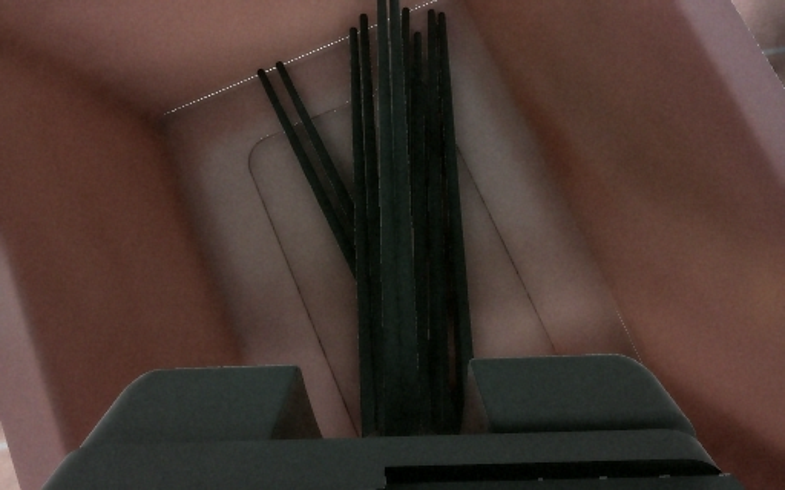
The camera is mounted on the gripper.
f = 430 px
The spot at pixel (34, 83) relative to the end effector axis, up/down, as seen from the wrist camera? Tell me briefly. Offset is 11.3 centimeters up.
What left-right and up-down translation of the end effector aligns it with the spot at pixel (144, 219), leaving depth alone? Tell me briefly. Just 10.3 centimeters left and 6.1 centimeters up.
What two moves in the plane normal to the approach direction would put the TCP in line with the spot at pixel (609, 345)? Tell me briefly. Shift it 9.4 centimeters right and 0.3 centimeters up.
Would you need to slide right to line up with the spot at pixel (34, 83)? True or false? false
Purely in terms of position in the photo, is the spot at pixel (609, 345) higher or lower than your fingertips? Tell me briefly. The spot at pixel (609, 345) is higher in the photo.
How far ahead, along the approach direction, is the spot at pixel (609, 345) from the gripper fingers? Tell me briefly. The spot at pixel (609, 345) is 4.8 centimeters ahead.
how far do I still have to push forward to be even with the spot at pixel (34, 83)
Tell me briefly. Estimated 5.4 centimeters.
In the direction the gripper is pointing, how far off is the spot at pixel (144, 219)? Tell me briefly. It's 5.3 centimeters.
